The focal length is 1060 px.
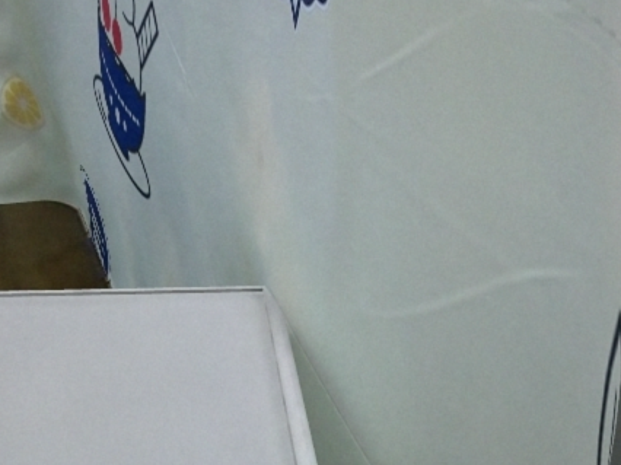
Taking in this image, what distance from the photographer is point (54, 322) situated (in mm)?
486

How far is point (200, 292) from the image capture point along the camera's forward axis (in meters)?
0.517

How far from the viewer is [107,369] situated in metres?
0.451

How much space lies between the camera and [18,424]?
413 millimetres

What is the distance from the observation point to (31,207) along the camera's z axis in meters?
1.175

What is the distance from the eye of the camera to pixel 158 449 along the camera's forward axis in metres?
0.401

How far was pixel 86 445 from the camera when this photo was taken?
402 mm

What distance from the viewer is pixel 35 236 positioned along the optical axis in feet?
3.629
